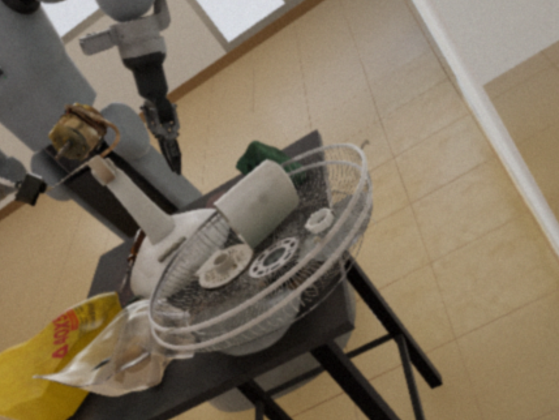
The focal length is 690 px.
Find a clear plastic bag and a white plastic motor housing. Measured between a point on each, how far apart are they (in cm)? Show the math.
Clear plastic bag: at (123, 350), depth ≈ 105.6 cm
White plastic motor housing: at (256, 215), depth ≈ 110.8 cm
Offset across the image ≈ 28.6 cm
Depth offset = 110.8 - 105.6 = 5.2 cm
Straight-line distance = √(offset across the image² + depth offset²) = √(28.6² + 5.2²) = 29.1 cm
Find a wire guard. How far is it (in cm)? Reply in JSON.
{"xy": [153, 331], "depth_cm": 104.2}
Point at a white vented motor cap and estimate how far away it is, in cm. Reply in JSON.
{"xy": [223, 258], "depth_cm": 115.8}
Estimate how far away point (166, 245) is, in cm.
133.5
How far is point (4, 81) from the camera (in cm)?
147.0
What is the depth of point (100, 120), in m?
1.233
